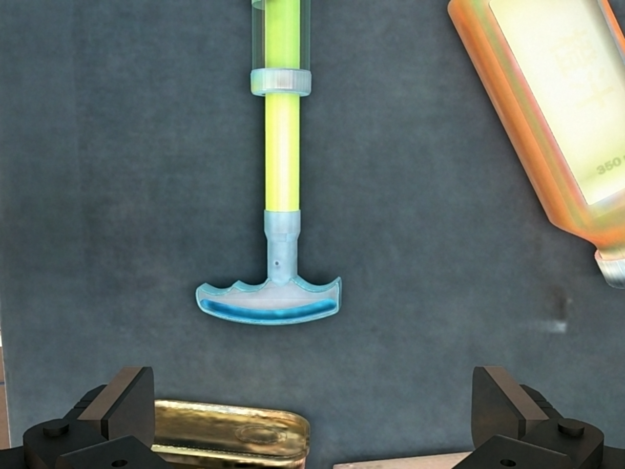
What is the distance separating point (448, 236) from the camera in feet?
1.11

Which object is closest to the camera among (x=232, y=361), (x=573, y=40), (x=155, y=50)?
(x=573, y=40)

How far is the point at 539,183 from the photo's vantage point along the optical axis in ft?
1.02

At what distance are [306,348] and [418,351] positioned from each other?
0.202ft

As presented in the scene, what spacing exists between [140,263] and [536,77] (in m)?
0.22

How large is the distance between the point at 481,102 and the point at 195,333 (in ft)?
0.64

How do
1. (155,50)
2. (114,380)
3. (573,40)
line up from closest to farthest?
(114,380) < (573,40) < (155,50)

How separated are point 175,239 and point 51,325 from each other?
0.275 feet

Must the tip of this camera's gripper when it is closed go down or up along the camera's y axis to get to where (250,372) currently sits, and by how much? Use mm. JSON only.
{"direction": "down", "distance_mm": 32}

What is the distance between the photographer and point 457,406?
35.0 cm

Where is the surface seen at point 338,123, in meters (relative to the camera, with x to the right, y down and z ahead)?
(0.013, -0.058, 0.330)

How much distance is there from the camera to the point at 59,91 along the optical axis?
1.075 ft

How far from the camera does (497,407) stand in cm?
14.6

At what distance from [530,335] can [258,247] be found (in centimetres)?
15.6

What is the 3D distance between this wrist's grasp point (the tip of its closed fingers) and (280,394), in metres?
0.18

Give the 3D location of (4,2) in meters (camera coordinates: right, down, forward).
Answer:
(-0.157, -0.118, 0.322)

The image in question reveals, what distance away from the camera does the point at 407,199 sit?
335 mm

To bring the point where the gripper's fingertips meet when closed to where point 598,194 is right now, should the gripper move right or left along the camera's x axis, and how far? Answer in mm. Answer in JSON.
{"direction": "right", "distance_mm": 133}

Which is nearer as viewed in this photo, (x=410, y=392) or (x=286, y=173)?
(x=286, y=173)

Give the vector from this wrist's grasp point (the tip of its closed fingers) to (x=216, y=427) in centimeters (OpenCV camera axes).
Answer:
(-5.0, 5.7, 15.4)

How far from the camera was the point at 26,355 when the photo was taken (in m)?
0.35

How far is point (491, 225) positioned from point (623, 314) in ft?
0.29

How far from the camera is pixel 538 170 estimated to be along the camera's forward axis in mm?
302

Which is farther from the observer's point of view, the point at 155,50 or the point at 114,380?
the point at 155,50

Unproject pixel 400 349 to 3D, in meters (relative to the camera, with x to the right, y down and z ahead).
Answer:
(0.048, 0.063, 0.345)

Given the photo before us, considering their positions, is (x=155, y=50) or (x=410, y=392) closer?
(x=155, y=50)

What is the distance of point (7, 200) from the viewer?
33.5 cm
